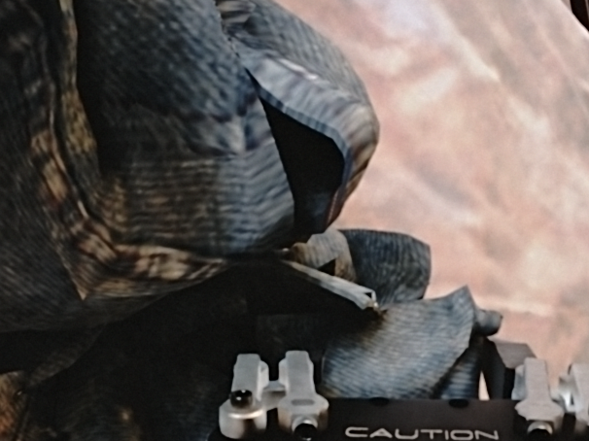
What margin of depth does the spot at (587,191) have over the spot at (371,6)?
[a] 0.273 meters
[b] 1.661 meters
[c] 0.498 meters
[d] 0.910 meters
[a]
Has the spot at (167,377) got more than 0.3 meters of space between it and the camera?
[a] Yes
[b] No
[b]
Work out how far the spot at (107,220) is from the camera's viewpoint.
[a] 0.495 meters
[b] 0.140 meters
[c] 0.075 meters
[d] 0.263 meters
[b]
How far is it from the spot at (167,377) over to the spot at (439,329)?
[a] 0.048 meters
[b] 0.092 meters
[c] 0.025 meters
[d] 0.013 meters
[b]
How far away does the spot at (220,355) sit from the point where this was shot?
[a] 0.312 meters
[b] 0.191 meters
[b]
